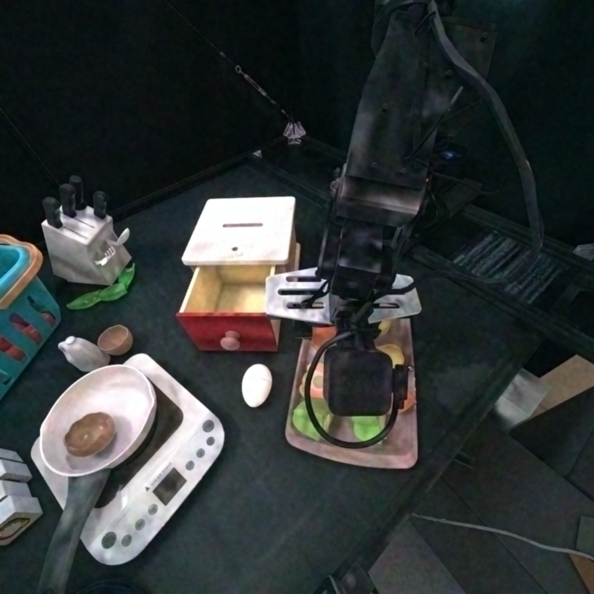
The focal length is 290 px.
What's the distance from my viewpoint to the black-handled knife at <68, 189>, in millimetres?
407
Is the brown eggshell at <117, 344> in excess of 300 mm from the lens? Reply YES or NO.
YES
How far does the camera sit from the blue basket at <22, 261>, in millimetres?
384
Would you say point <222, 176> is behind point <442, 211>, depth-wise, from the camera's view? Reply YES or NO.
YES
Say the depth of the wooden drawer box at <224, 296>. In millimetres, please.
469
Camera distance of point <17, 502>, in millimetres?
295
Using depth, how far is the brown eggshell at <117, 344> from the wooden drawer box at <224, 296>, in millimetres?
175
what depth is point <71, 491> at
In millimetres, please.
270
